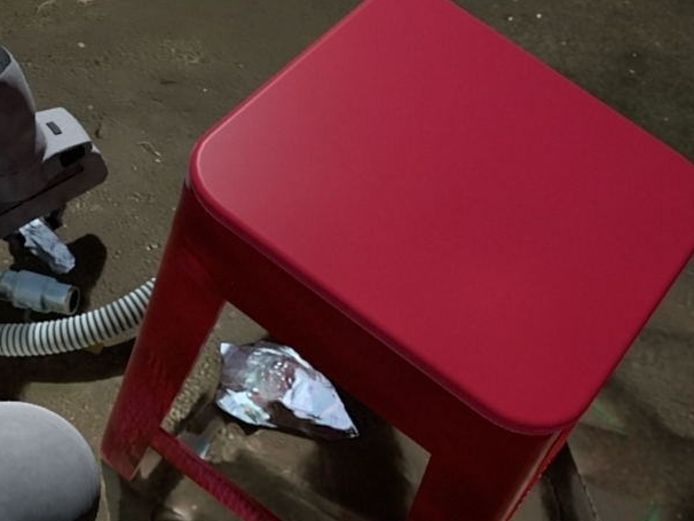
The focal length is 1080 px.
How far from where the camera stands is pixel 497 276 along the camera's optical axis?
786 mm

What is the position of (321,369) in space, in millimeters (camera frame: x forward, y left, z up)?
(823, 20, -83)

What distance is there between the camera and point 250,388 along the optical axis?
1209 millimetres

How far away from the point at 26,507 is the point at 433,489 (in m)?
0.358

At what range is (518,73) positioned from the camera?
909mm

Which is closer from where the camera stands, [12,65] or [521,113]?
[521,113]

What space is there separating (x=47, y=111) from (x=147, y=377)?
383 millimetres

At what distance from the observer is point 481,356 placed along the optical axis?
0.744 m

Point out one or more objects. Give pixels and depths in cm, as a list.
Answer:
- pale valve fitting (20, 291): 124.3 cm
- red plastic stool (533, 285): 78.7 cm
- crumpled silver foil (277, 379): 121.7 cm

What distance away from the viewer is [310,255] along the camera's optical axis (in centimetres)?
76.2

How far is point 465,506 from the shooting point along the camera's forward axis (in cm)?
81.8

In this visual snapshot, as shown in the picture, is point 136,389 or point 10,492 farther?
point 136,389

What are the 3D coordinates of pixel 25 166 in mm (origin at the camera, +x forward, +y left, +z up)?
(1144, 337, 98)

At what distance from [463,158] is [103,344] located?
572 millimetres

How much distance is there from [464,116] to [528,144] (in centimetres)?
5.6

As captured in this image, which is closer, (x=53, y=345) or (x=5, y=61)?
(x=5, y=61)

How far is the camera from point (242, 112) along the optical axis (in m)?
0.824

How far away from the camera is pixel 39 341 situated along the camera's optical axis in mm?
1201
